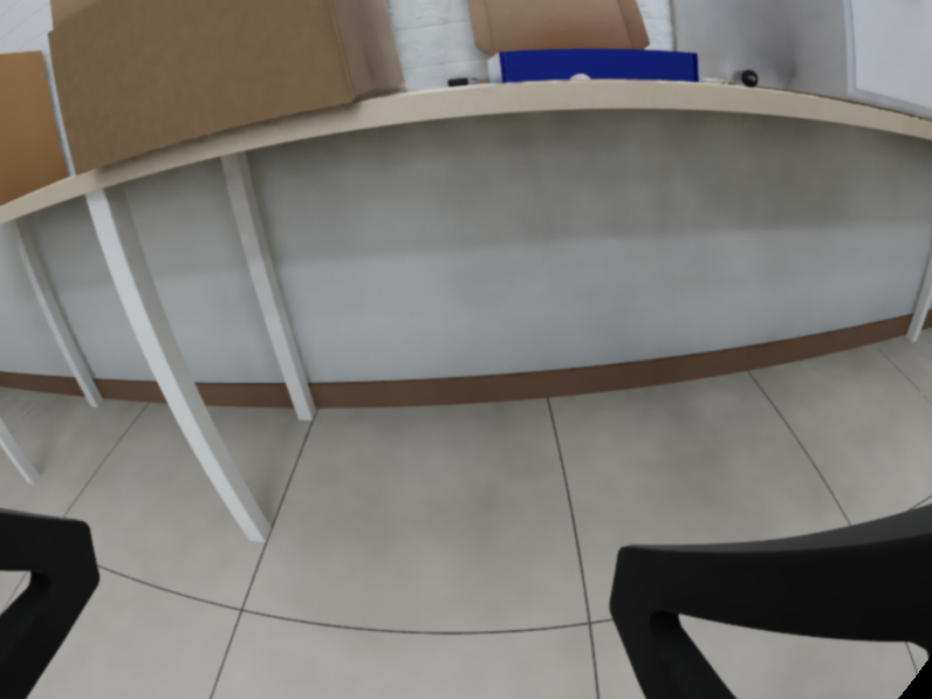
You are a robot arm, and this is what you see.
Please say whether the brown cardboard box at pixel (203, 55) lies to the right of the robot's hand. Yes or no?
No.
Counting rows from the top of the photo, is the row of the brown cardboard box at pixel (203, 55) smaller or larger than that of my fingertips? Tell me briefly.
The row number is smaller for the brown cardboard box at pixel (203, 55).
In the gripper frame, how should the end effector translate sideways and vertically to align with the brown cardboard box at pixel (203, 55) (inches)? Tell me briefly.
Shift 6.6 in left and 11.4 in up.
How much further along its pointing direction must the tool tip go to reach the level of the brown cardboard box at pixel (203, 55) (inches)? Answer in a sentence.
Projected onto the approach axis, the distance from the fingertips to the brown cardboard box at pixel (203, 55) comes to 9.4 in.
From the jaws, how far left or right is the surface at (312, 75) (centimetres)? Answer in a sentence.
To line the gripper up with the surface at (312, 75), it needs to move 6.5 cm left.
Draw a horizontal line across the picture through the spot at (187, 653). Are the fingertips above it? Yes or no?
Yes.
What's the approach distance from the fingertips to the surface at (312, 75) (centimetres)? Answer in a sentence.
Projected onto the approach axis, the distance from the fingertips to the surface at (312, 75) comes to 25.0 cm.
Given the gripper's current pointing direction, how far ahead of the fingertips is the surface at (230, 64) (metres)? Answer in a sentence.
The approach depth from the fingertips to the surface at (230, 64) is about 0.245 m.
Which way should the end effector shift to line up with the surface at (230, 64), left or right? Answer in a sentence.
The side of the gripper that the surface at (230, 64) is on is the left.
